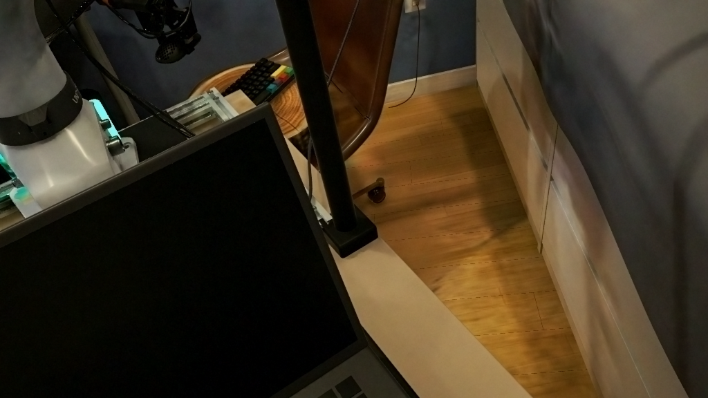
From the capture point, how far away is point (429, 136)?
6.636ft

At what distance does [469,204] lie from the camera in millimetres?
1772

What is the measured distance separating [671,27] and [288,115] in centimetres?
76.6

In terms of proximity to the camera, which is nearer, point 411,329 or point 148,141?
point 411,329

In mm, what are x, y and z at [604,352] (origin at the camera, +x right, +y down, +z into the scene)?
(519, 319, 1205)

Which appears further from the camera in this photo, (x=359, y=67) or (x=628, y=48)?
(x=359, y=67)

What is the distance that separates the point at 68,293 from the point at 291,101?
102.9 centimetres

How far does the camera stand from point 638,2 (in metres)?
0.93

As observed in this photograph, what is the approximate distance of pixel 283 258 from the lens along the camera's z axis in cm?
42.4

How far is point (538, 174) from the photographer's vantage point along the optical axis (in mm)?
1500

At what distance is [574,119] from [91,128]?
2.844 feet

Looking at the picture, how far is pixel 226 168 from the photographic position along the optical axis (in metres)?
0.38

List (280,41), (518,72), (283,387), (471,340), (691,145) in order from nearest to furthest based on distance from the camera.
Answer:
(283,387) < (471,340) < (691,145) < (518,72) < (280,41)

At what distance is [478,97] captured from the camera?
213.5 cm

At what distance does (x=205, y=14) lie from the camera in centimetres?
187.4

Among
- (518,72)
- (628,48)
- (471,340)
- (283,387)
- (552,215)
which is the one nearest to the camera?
(283,387)

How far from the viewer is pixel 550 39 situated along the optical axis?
1211mm

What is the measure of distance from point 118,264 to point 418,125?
1.77m

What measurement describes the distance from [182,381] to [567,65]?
38.21 inches

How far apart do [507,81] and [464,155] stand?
304 millimetres

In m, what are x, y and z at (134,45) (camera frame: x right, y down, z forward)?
(-0.722, -0.504, 1.912)

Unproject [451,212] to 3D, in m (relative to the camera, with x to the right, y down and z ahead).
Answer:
(0.296, 0.041, 1.762)

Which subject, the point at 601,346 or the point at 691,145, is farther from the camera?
the point at 601,346
